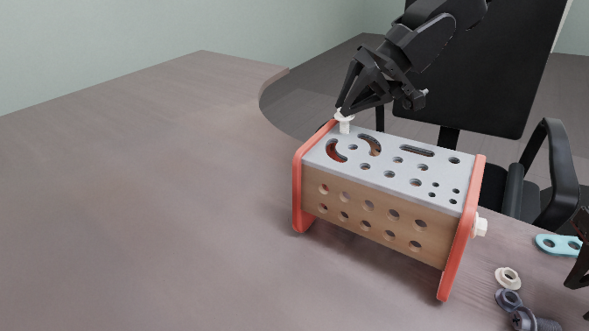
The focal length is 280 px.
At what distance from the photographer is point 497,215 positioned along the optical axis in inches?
18.88

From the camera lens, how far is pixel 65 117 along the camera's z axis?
0.984 m

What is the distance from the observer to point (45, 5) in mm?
1516

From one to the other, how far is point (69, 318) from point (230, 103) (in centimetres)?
65.2

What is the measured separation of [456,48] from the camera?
0.864 m

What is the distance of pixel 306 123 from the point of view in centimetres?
217.6

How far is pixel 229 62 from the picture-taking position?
1.277 metres

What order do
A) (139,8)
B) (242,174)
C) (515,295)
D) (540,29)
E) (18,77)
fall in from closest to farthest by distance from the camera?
1. (515,295)
2. (242,174)
3. (540,29)
4. (18,77)
5. (139,8)

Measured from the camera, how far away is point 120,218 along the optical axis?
1.951 ft

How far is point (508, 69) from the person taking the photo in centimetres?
80.5

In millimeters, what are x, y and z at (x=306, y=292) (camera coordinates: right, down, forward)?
(22, 178, 429)

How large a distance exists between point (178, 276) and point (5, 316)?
0.235 metres

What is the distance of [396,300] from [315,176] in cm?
20.3

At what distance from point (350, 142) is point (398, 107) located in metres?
0.744

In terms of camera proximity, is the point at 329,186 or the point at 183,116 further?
the point at 183,116

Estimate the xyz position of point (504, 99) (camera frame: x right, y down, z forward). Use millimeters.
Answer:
(691, -220, 847)

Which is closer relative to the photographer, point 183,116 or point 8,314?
point 8,314
